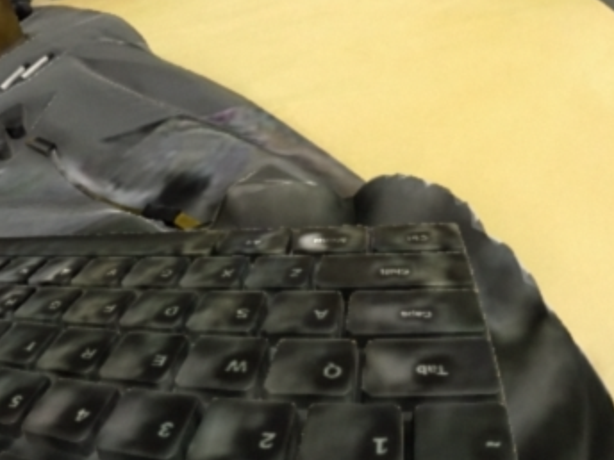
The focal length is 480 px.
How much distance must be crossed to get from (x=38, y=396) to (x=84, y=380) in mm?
11

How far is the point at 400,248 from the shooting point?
0.438 ft

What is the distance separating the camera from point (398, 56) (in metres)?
0.33

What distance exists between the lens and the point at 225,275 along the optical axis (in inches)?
5.10

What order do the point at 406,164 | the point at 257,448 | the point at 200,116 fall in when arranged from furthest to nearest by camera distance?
the point at 200,116 → the point at 406,164 → the point at 257,448

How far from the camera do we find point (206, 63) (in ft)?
1.13

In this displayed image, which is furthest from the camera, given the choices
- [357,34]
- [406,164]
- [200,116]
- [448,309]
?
[357,34]

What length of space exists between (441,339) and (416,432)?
0.085 feet

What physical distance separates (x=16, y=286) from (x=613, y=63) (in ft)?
1.37

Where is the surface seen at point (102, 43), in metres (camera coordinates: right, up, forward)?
(-0.184, 0.171, 0.385)

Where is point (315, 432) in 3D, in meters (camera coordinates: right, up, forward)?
(0.002, -0.034, 0.076)

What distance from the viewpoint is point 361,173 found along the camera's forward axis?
24.0 cm

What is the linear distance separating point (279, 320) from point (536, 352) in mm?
72

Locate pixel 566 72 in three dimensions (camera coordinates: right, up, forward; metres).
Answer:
(0.193, 0.116, 0.306)

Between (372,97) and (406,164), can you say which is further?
(372,97)

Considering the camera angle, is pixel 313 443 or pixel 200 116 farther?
pixel 200 116

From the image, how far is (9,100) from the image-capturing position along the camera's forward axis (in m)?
0.33

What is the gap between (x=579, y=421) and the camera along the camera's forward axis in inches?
4.01

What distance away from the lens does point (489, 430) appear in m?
0.07

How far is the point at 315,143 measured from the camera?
26.1cm

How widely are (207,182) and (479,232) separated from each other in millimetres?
137

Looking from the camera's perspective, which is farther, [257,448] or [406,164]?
[406,164]

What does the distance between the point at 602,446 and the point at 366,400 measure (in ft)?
0.26
